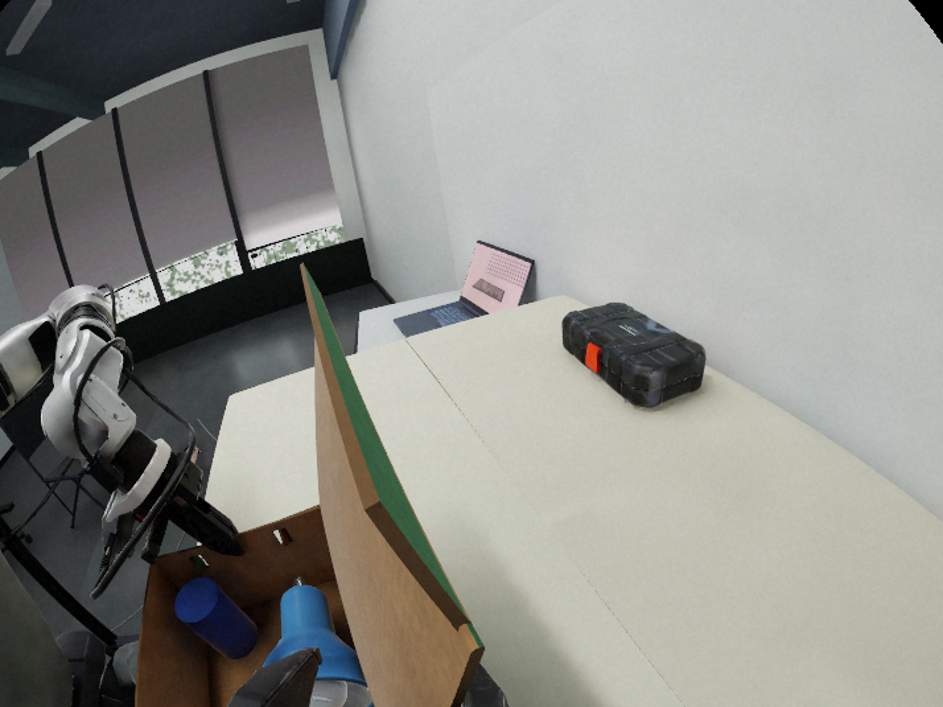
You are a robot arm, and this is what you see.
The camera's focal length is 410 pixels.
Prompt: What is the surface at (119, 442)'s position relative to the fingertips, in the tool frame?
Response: 22.2 centimeters left / 0.4 centimeters up / 13.3 centimeters forward

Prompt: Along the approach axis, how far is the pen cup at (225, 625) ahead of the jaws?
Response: 15.5 centimeters

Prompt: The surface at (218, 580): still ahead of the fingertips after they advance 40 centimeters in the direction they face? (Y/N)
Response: N

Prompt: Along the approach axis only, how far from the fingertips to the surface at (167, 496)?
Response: 10.9 centimeters

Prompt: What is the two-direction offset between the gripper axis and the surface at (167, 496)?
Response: 15.9 centimeters left / 1.9 centimeters down

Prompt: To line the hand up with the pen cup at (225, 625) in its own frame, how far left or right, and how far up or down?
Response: 18.6 centimeters left / 17.2 centimeters down

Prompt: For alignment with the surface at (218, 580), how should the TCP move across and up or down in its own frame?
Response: 21.4 centimeters left / 16.0 centimeters down

